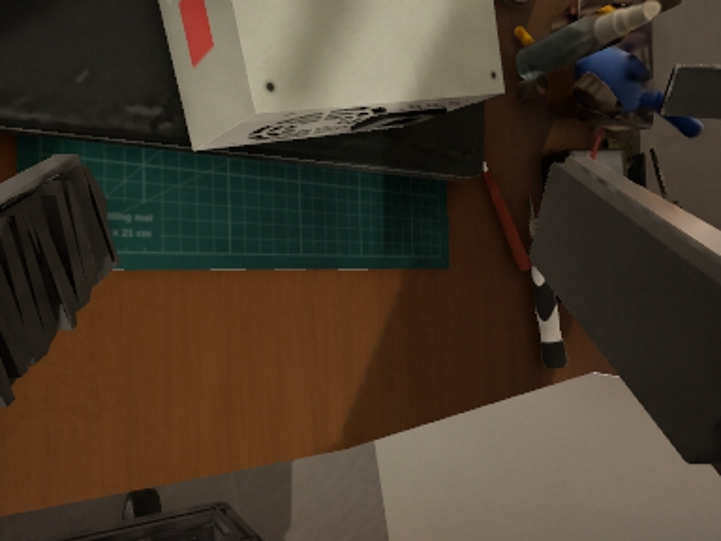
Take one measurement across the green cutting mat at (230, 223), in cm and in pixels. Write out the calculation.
Real size: about 7.2 cm
Edge pixels: (225, 270), (237, 158)
Size in pixels = sqrt((237 - 225)^2 + (270 - 158)^2) = 113 px
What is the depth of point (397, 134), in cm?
34.7
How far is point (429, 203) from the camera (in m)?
0.393
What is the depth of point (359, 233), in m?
0.354
